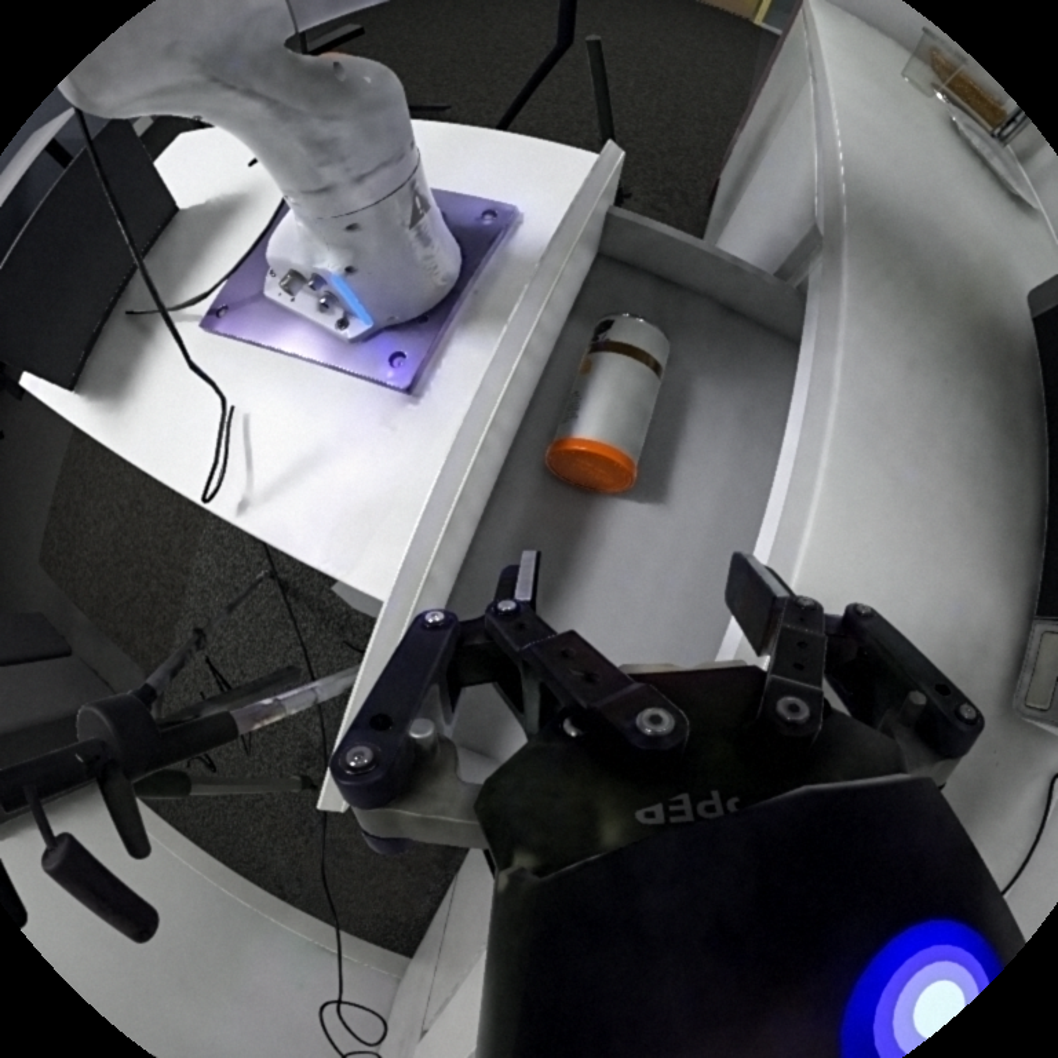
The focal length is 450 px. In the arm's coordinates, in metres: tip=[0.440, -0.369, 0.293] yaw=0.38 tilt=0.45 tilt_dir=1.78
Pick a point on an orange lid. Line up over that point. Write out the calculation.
Orange lid: at (573, 467)
Going straight down, the gripper lands at: (572, 567)
Gap right in the picture: about -0.002 m
Gap up in the picture: about 0.082 m
Picture right, in the arm's axes = (cos(yaw), sin(yaw)) = (cos(0.38), sin(0.38)) = (0.929, 0.371)
Picture up, in the arm's axes = (-sin(yaw), cos(yaw)) = (-0.371, 0.929)
Move = gap right * picture right + gap up * picture up = -0.002 * (0.929, 0.371) + 0.082 * (-0.371, 0.929) = (-0.032, 0.075) m
Target = tip + move = (0.440, -0.369) + (-0.032, 0.075) = (0.408, -0.294) m
Distance to move = sqrt((-0.032)^2 + 0.075^2) = 0.082 m
Lined up already (within 0.02 m)? 0.082 >= 0.02, so no
